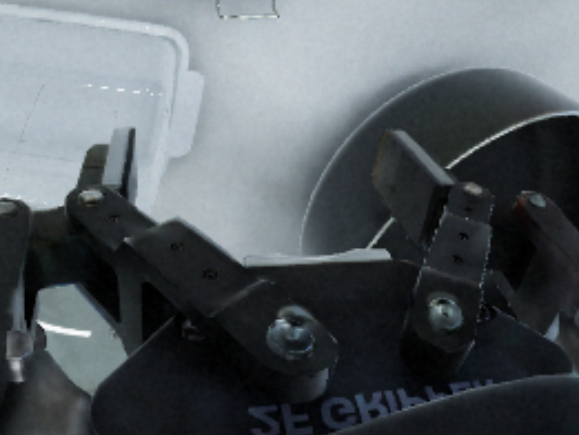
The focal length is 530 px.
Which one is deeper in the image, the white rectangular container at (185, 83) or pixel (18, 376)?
The white rectangular container at (185, 83).
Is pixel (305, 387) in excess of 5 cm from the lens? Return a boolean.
True
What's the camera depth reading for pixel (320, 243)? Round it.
Approximately 32 cm.
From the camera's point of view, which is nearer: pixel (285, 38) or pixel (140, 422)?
Pixel (140, 422).
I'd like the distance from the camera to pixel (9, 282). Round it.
Approximately 8 cm.
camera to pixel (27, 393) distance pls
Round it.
Approximately 7 cm.
